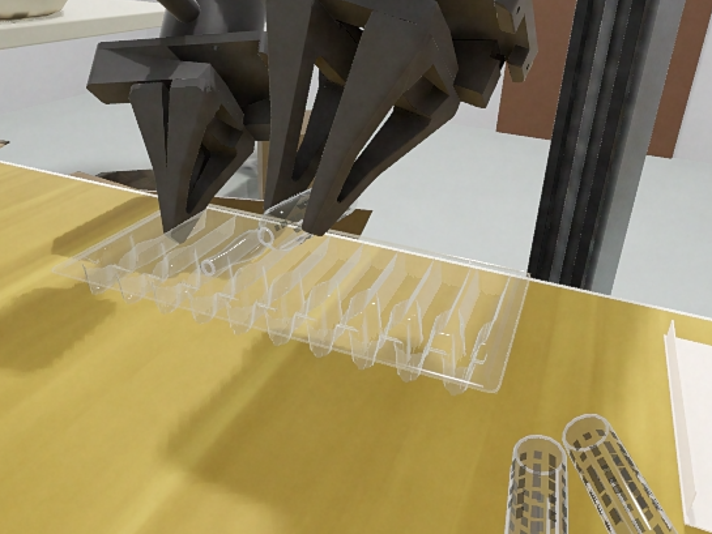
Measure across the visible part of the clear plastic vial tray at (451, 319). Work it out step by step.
Physical span: about 19.3 cm
Edge pixels: (107, 238), (513, 339)
Apparent span = sqrt((513 - 107)^2 + (339 - 238)^2) = 418 px
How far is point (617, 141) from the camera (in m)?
0.78
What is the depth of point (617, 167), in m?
0.79
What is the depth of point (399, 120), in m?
0.24
